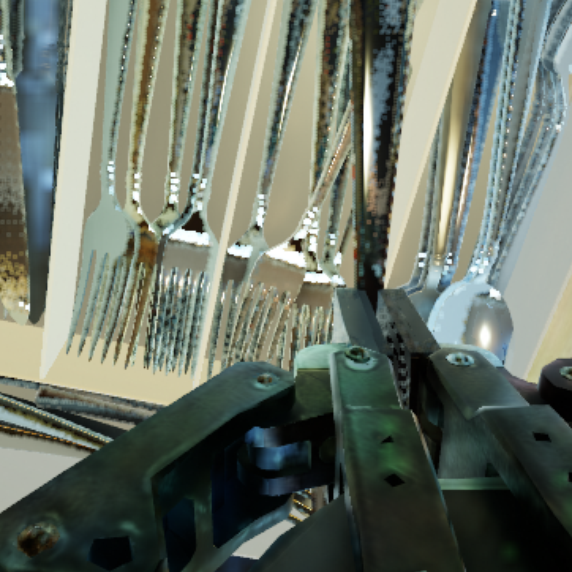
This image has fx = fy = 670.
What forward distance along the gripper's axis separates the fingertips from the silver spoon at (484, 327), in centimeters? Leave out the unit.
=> 12.6
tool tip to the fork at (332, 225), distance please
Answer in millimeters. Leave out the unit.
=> 138
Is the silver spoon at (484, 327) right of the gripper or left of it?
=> right
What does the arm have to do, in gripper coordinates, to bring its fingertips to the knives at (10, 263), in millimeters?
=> 139 left, 33 down and 136 forward
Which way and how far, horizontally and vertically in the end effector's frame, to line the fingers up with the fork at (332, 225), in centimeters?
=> 0.9 right and 1.6 down
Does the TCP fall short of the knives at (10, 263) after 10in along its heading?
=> Nope
